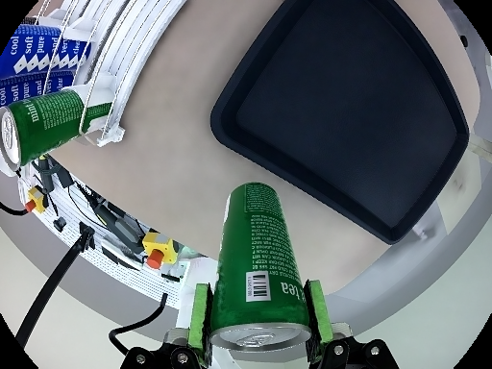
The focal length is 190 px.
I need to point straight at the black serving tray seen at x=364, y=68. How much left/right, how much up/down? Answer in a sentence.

Lining up the fingers on the black serving tray means moving them 12.9 cm right and 14.7 cm up.

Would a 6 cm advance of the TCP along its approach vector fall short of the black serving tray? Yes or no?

Yes

